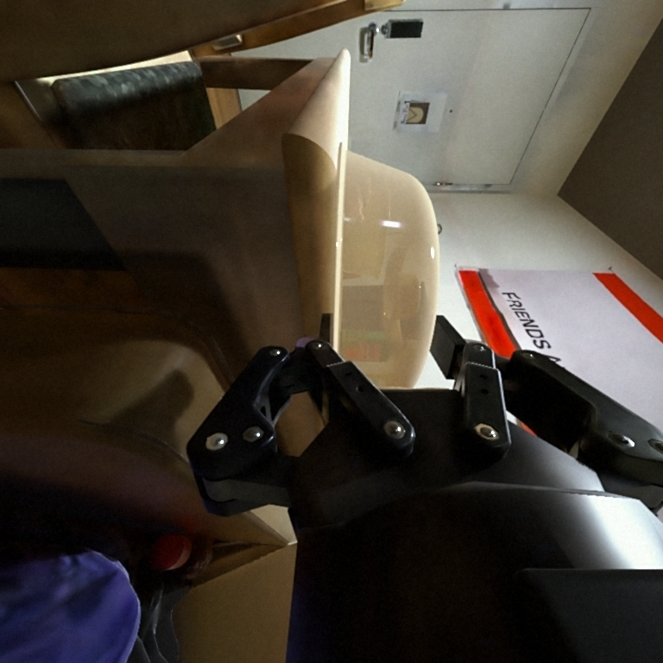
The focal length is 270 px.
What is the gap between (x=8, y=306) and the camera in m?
0.166

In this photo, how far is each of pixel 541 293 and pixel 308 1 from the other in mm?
1651

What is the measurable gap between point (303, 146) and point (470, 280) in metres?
1.620

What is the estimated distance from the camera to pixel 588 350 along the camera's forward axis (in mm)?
1148

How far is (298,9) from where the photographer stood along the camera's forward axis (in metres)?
0.212

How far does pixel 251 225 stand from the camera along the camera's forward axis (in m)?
0.154

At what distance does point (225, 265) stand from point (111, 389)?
0.304 feet

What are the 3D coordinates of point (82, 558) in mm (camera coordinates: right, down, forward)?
(-168, 153, 180)

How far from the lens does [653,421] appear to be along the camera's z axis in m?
0.940

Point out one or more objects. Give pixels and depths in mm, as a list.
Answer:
- plastic dome lid (374, 219): 130 mm

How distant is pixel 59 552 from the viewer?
0.177 m

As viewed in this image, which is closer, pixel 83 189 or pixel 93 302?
pixel 83 189

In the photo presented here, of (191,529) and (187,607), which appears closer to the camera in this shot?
(191,529)

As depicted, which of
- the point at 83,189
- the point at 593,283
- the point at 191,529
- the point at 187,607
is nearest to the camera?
the point at 83,189

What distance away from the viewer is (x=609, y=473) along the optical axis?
77mm

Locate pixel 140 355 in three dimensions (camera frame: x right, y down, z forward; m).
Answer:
(-0.101, 0.013, 0.141)

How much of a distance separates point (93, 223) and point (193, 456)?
0.173 meters

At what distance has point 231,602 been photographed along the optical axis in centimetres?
46.3
